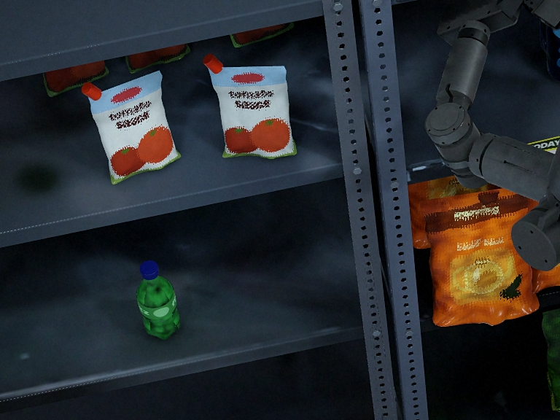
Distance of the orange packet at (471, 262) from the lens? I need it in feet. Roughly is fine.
That's 11 ft.
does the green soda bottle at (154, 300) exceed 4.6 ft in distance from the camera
Yes.
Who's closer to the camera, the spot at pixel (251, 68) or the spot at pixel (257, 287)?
the spot at pixel (251, 68)
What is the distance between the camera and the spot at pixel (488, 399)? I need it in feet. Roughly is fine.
That's 12 ft.
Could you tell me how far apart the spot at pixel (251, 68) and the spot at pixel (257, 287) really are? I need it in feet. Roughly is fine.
Estimated: 2 ft.
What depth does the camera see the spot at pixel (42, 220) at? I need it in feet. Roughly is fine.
Approximately 10 ft.
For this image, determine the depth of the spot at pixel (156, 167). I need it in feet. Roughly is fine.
I'd estimate 10 ft.
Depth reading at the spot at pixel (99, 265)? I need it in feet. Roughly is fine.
Looks like 12 ft.
